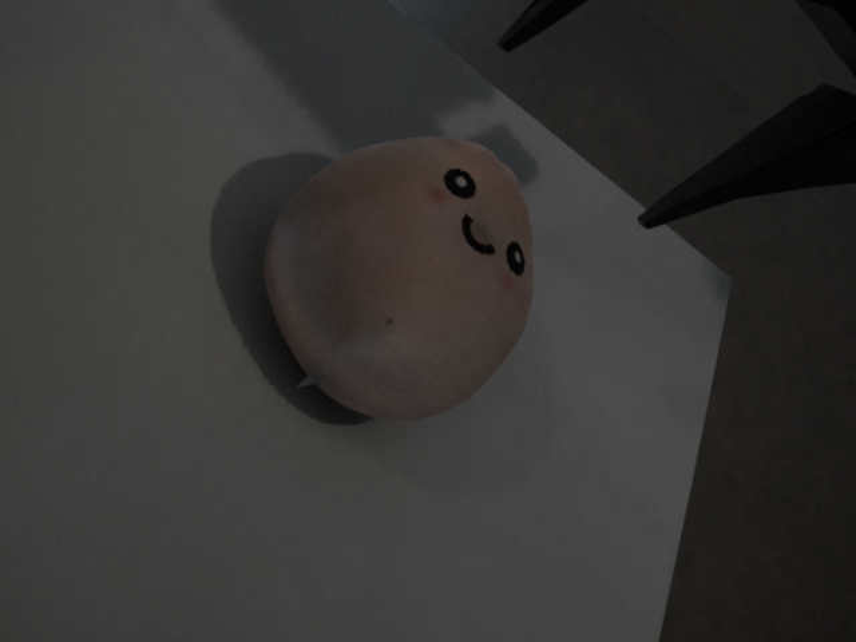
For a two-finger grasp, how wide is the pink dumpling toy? 3.4 inches
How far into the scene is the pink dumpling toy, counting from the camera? 35.5 inches
